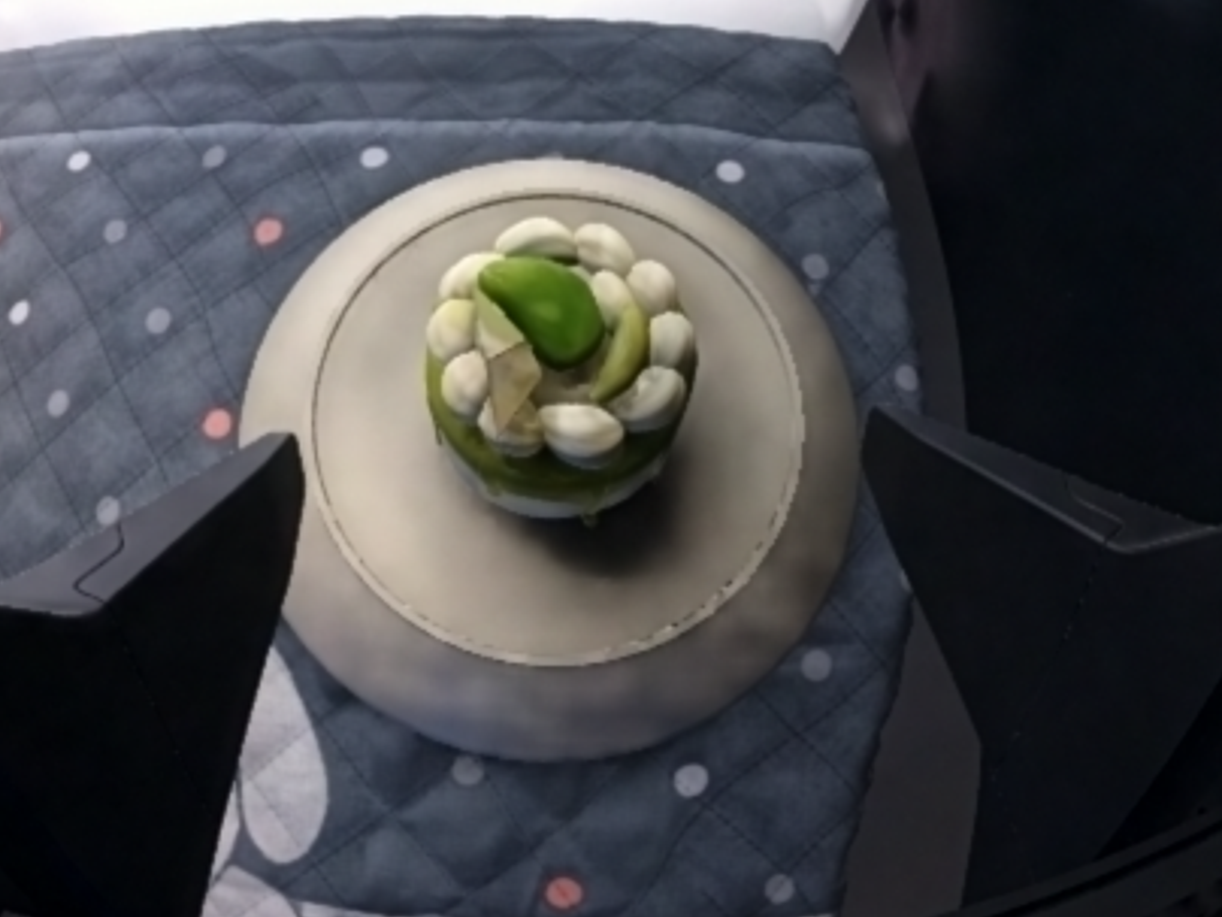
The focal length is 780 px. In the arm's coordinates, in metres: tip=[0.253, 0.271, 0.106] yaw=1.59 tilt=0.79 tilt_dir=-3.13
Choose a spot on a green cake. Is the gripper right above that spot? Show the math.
Green cake: pixel (548, 425)
Going straight down, the gripper lands at: (563, 543)
Error right in the picture: about -0.004 m
Error up in the picture: about 0.018 m
Picture right, in the arm's axes = (cos(yaw), sin(yaw)) = (cos(1.59), sin(1.59)) = (-0.019, 1.000)
Picture up, in the arm's axes = (-sin(yaw), cos(yaw)) = (-1.000, -0.019)
Move = error right * picture right + error up * picture up = -0.004 * (-0.019, 1.000) + 0.018 * (-1.000, -0.019) = (-0.018, -0.004) m
New position = tip + move = (0.253, 0.271) + (-0.018, -0.004) = (0.235, 0.267) m
Distance to move = sqrt((-0.018)^2 + (-0.004)^2) = 0.018 m
Lined up (within 0.02 m)? 0.018 < 0.02, so yes
